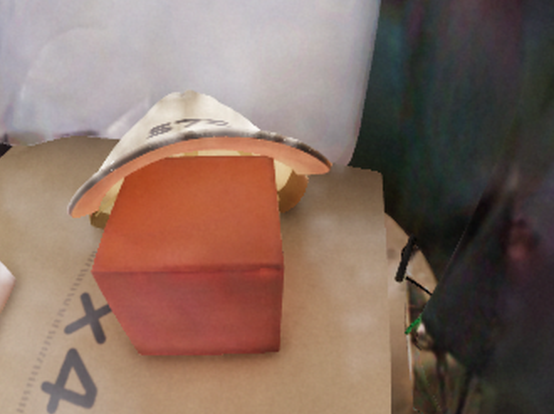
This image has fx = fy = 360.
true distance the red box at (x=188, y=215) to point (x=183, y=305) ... 5.2 cm
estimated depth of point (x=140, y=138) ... 25.8 cm
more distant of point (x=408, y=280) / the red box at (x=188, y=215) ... Point (x=408, y=280)
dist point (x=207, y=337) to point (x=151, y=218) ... 8.5 cm
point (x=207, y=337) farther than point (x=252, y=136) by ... 7.0 cm
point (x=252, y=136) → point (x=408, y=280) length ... 104.9 cm
